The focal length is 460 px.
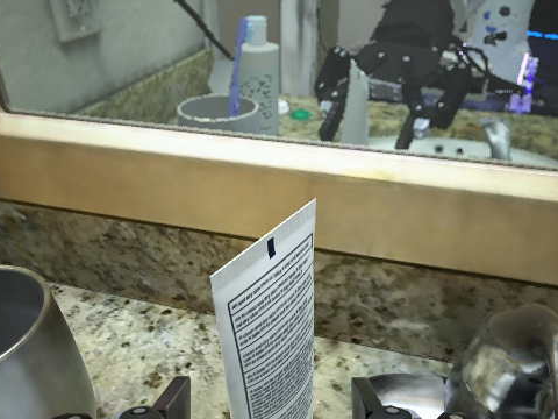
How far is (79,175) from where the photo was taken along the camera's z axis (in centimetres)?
32.0

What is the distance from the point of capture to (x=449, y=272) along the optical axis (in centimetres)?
27.7

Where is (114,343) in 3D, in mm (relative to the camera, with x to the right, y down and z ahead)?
(-119, 97, 333)

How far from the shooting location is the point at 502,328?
0.209 metres

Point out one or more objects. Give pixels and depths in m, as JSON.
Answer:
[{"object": "white tube", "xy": [267, 300], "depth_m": 0.169}, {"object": "chrome faucet", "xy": [521, 356], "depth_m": 0.193}]

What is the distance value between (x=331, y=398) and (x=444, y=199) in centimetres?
14.5

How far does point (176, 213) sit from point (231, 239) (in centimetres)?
4.2

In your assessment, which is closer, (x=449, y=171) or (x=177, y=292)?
(x=449, y=171)

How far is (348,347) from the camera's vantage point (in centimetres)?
32.6

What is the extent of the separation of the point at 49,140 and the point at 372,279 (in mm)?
236

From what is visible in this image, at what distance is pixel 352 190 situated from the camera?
0.872 ft

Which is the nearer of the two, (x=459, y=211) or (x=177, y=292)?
(x=459, y=211)

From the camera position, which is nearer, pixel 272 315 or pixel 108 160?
pixel 272 315

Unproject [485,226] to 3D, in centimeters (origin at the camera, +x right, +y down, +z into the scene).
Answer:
(11.6, 0.9, 25.4)

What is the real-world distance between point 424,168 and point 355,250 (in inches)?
2.70

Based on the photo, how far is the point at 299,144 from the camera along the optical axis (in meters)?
0.274

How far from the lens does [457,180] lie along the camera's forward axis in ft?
0.813

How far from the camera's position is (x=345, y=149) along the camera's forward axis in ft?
0.878
